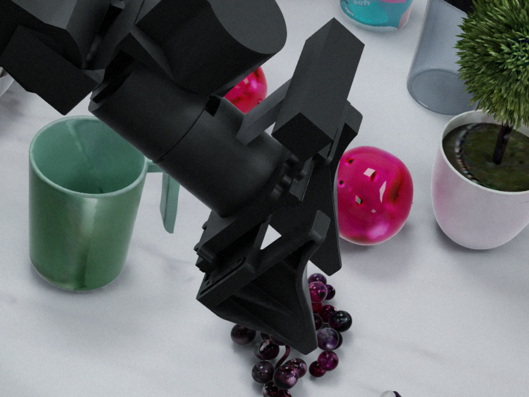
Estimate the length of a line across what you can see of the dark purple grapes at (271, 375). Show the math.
Real size ≈ 3.7 cm
Edges: (251, 374), (299, 378)
Size in the image = sqrt((299 - 251)^2 + (378 - 374)^2) = 48 px
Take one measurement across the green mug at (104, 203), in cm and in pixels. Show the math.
Real size ≈ 11.3 cm
Edges: (28, 203), (178, 203)
Size in the image = 178 - 28 = 150 px
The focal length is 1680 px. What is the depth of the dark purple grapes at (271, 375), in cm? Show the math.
Distance = focal length * real size / size in the image = 1680 * 3.7 / 48 = 129.5 cm
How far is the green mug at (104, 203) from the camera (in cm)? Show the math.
Distance = focal length * real size / size in the image = 1680 * 11.3 / 150 = 126.6 cm
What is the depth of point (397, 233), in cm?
138.9
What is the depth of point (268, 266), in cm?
97.6
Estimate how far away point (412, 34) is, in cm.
157.4
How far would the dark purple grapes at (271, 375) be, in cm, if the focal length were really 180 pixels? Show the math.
Distance = focal length * real size / size in the image = 180 * 3.7 / 48 = 13.9 cm
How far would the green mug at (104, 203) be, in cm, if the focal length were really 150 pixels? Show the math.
Distance = focal length * real size / size in the image = 150 * 11.3 / 150 = 11.3 cm
